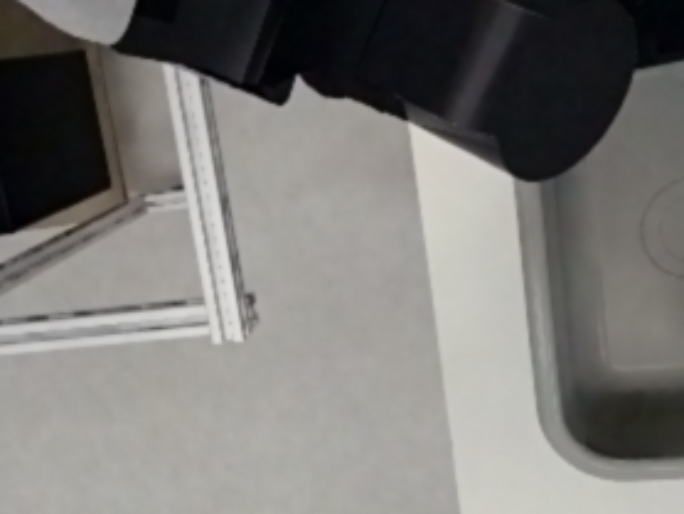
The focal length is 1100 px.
Q1. Say how far the point at (x=458, y=102) is from the point at (x=13, y=478). [inches]
A1. 50.7

Q2. Is the camera closer to the point at (x=458, y=102) than to the point at (x=30, y=333)?
A2. Yes.

Q3. What's the camera depth reading for the point at (x=638, y=288)? [inches]
A3. 25.8

Q4. Out of the point at (x=665, y=335) and the point at (x=421, y=404), which is closer in?
A4. point at (x=665, y=335)

Q5. How far is the point at (x=13, y=478) from me, looking through this camera? [inches]
A5. 57.6

Q6. Any idea how far the point at (x=665, y=335) is from the point at (x=638, y=288)? [inches]
A6. 1.2

